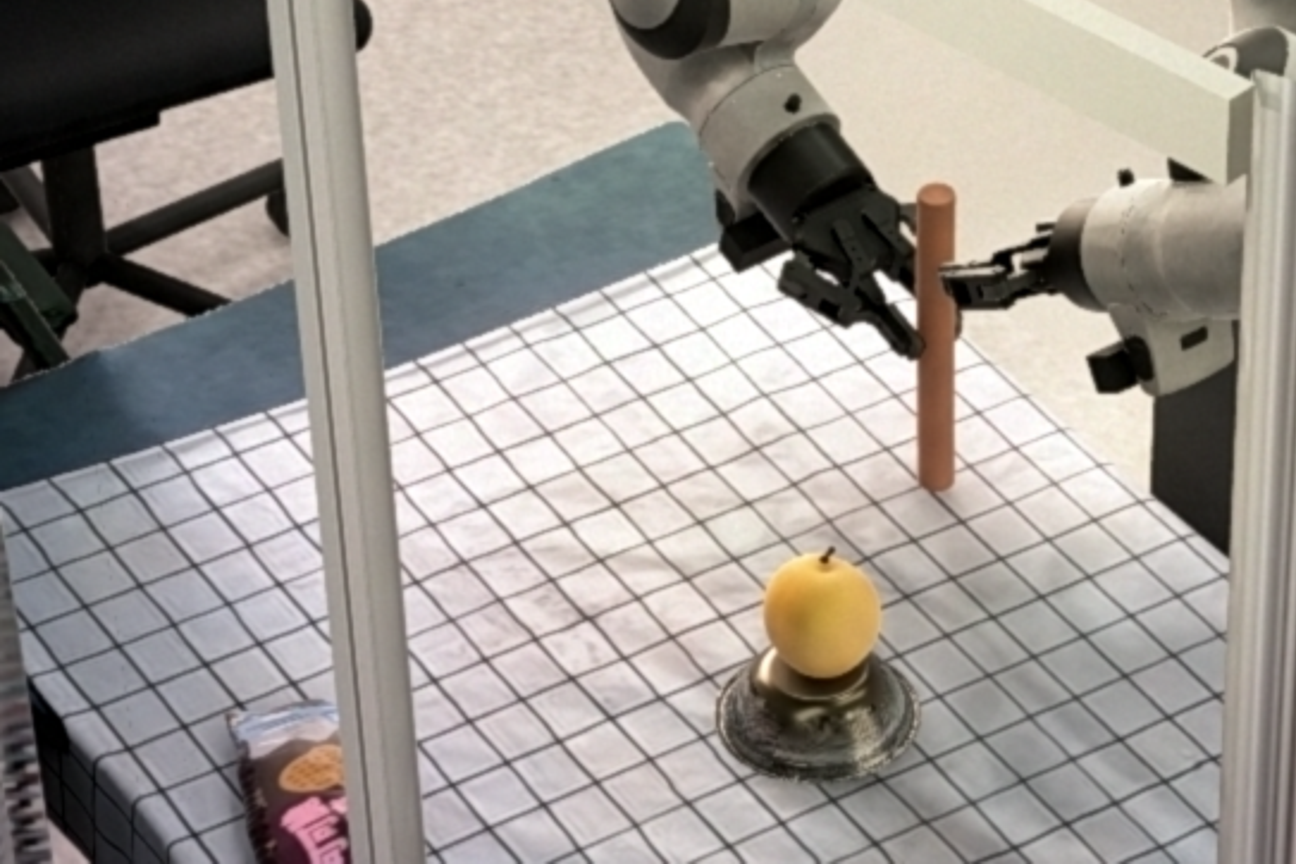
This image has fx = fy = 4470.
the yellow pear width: 8 cm.
